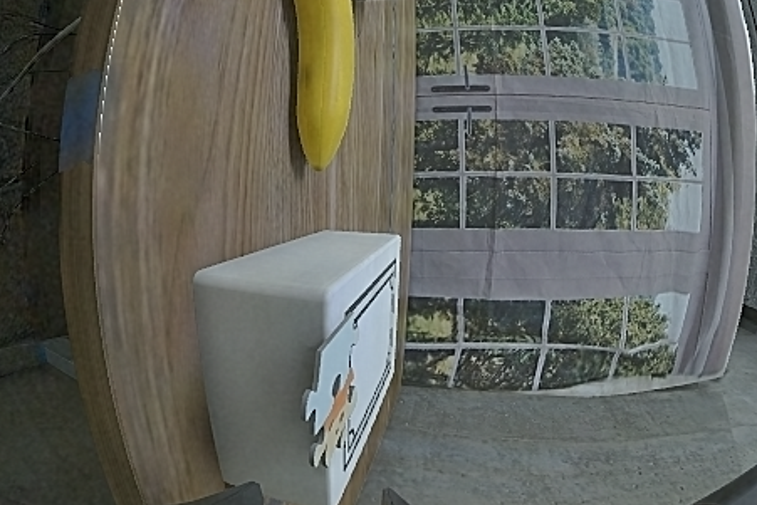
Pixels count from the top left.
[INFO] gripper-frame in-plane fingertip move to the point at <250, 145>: 2 inches to the left, 4 inches up
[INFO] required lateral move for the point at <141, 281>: Left
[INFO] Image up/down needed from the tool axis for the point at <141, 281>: Up
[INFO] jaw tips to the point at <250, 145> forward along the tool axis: 4 inches
